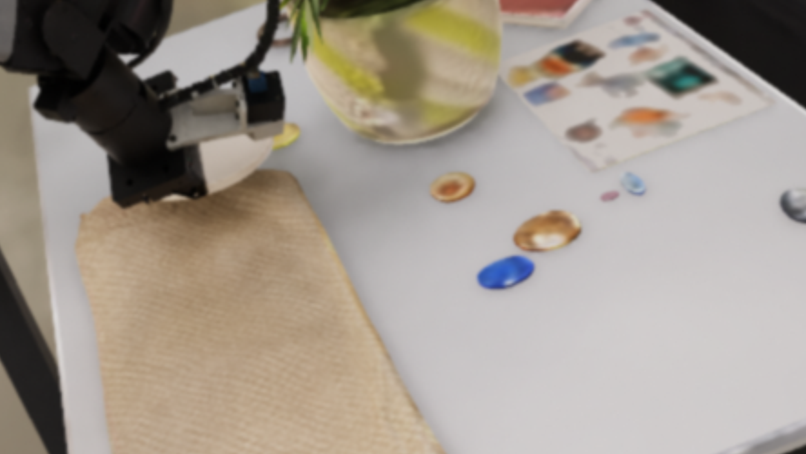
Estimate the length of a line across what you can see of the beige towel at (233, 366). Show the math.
Physical size ≈ 20.6 cm
Edges: (103, 402), (375, 327)
Size in the image = √((375 − 103)² + (402 − 327)²) = 282 px
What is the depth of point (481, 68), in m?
1.049
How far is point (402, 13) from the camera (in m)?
0.994
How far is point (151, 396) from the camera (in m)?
0.892
